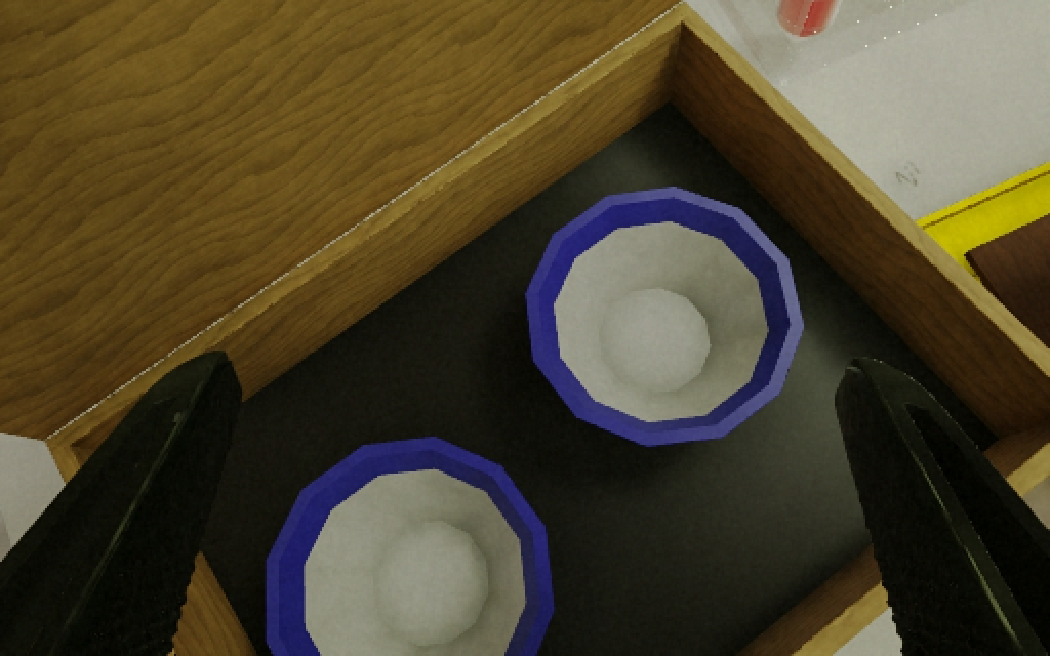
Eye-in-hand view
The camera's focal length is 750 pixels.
**Estimate the dish near (636, 347)'s real width, not how big it looks in the image. (Unit: cm) Round it.**
Looks like 8 cm.

